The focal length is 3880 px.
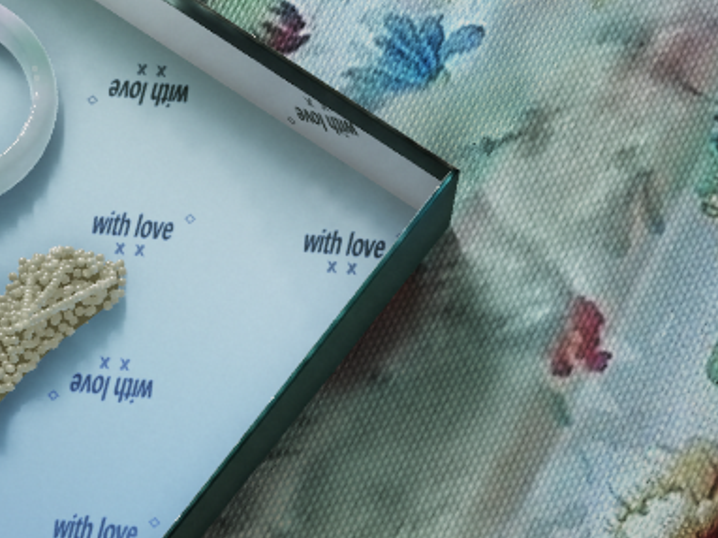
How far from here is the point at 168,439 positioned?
1.08 m

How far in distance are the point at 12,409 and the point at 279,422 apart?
77 millimetres

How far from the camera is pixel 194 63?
1.13 meters

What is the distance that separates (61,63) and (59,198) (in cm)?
4.4

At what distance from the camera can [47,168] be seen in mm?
1119

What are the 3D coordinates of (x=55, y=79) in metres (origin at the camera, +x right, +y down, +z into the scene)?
(-0.088, -0.055, 1.126)

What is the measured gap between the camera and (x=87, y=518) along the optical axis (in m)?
1.07

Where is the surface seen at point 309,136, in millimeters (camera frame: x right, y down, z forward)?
(-14, -38, 1122)

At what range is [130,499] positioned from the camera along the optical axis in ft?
3.53

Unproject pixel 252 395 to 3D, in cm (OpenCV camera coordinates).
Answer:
(-3.0, 3.6, 108.9)

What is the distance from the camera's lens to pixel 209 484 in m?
1.04

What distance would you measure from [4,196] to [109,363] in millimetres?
61

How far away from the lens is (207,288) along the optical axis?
110.3cm

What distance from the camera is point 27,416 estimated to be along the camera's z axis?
1086 millimetres

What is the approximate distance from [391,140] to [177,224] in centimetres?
6.9

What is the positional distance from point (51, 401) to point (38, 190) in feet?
0.22

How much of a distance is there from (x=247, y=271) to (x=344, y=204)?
0.116ft

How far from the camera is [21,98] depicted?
1.13 m
